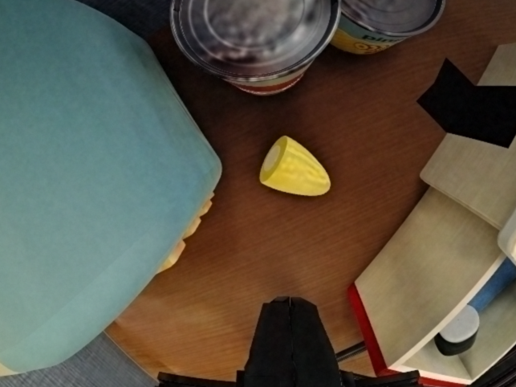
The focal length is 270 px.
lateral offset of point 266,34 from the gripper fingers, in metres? 0.008m to the left
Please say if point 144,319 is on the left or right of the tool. left
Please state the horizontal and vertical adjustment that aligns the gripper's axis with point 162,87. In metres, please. 0.057m to the left, 0.092m up
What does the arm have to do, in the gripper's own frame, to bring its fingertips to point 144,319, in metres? 0.140m to the left, 0.107m down, 0.057m forward
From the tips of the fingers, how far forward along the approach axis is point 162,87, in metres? 0.041m
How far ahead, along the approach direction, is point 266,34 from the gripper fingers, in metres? 0.017m
